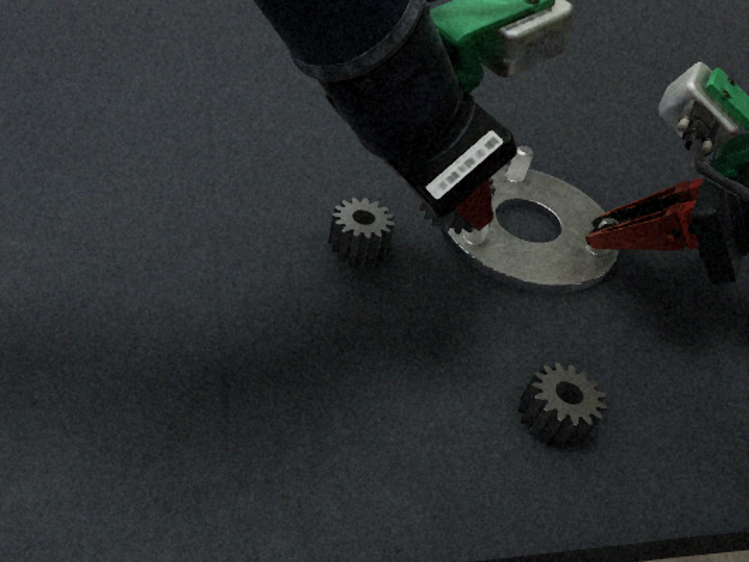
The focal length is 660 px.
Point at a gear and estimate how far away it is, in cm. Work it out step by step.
Position in the image: (552, 411)
Endpoints: (540, 441), (583, 370)
Size in pixels = √((583 − 540)² + (441 − 370)²) = 83 px
Real size ≈ 4.8 cm
Distance from the camera = focal length × real size / size in pixels = 660 × 4.8 / 83 = 38.2 cm
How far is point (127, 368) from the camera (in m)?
0.37
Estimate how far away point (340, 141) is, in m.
0.54
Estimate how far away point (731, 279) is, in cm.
38.7
